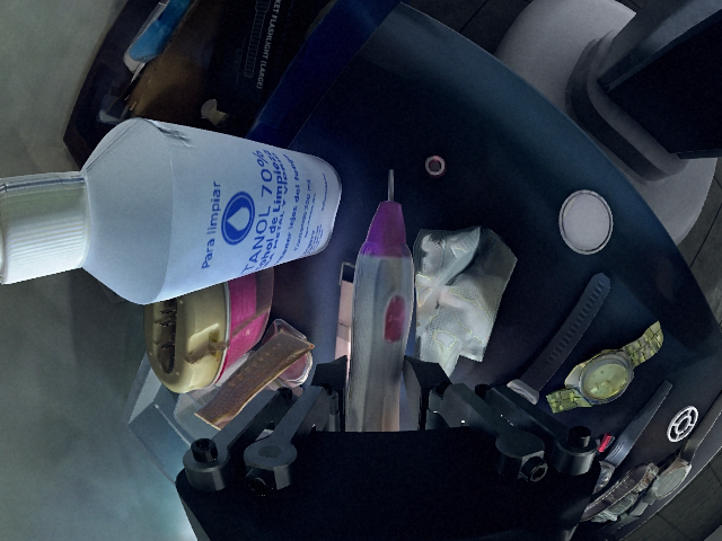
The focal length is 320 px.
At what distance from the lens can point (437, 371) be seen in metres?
0.12

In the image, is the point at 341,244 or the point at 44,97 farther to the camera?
the point at 44,97

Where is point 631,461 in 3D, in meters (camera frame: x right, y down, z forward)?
(0.260, 0.184, 0.187)

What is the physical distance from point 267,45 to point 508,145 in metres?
0.27

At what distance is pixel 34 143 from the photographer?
47.4cm

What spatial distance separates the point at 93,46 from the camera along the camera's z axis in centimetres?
45.6

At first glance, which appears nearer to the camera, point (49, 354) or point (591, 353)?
point (591, 353)

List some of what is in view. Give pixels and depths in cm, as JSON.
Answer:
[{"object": "white alcohol bottle", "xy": [188, 200], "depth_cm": 8.9}, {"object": "dark grey watch", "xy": [564, 338], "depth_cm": 19.0}, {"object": "round grey disc", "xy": [589, 210], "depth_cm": 17.8}, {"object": "crumpled white tissue", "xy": [448, 328], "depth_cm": 20.2}]

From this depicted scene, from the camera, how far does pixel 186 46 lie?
29.2 centimetres

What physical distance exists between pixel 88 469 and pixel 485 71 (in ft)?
1.69

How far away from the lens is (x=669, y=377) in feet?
0.56

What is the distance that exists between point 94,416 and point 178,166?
37.0 cm

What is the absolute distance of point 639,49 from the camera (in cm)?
19.8

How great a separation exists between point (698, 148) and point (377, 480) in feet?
1.78

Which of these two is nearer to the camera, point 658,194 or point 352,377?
point 352,377

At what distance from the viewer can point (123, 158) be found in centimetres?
7.5

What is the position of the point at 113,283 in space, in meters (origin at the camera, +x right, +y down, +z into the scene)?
(-0.085, 0.004, 0.086)

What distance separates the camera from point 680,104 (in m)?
0.20
